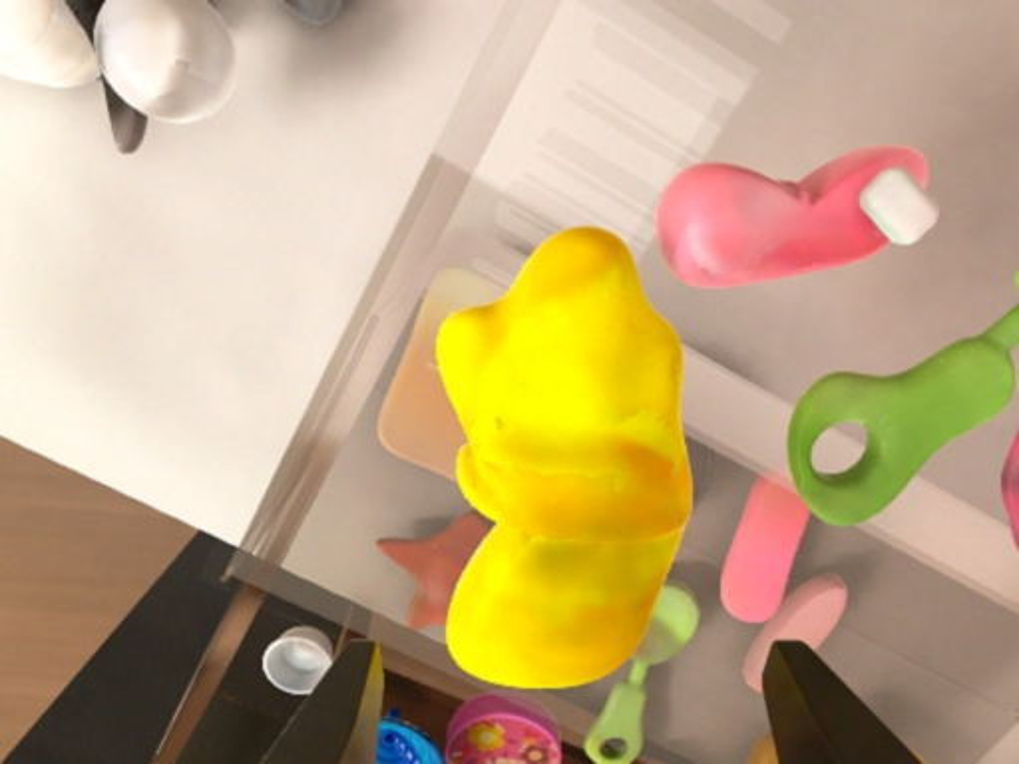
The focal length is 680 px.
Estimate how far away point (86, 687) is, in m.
0.400
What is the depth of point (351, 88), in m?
0.225
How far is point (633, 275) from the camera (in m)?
0.110
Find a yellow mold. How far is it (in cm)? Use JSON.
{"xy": [536, 402], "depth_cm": 11.1}
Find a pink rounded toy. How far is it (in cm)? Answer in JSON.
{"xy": [836, 203], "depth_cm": 10.0}
